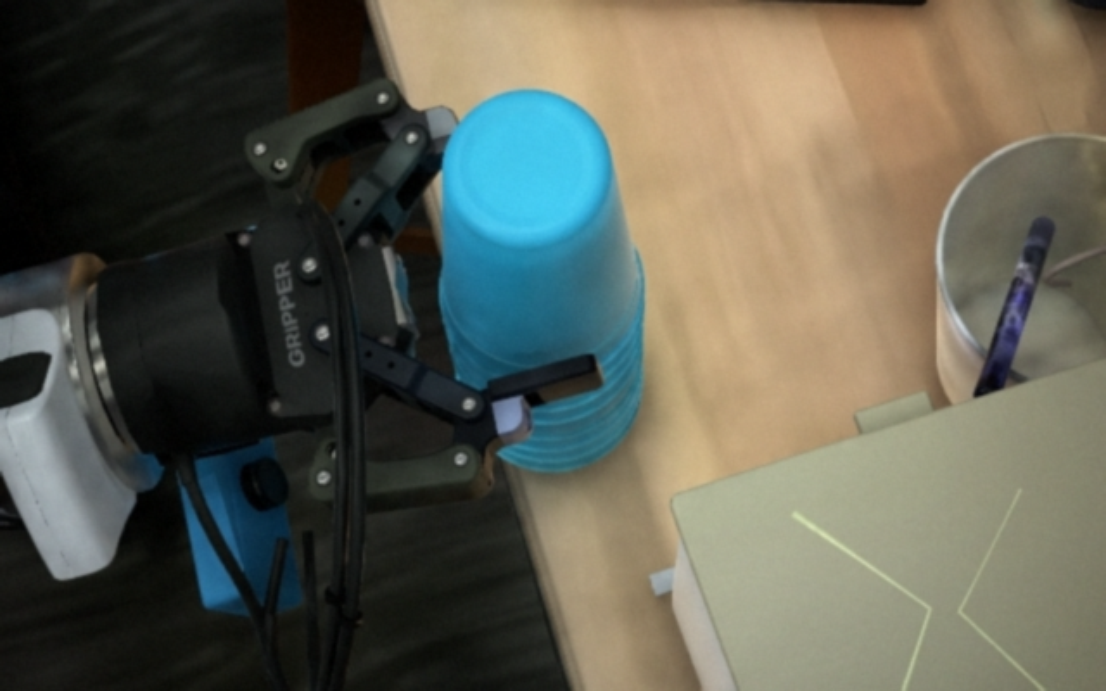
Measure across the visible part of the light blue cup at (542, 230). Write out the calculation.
Real size ≈ 6.1 cm
Edge pixels: (442, 240), (627, 222)
Apparent size = sqrt((627 - 442)^2 + (240 - 222)^2) = 186 px
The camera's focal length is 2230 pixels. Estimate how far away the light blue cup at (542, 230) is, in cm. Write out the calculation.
Distance from the camera = focal length * real size / apparent size = 2230 * 6.1 / 186 = 73.1 cm
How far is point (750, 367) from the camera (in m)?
0.925
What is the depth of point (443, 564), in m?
1.946
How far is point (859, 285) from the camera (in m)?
0.934
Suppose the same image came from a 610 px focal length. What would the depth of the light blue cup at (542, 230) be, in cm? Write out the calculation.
Distance from the camera = focal length * real size / apparent size = 610 * 6.1 / 186 = 20.0 cm
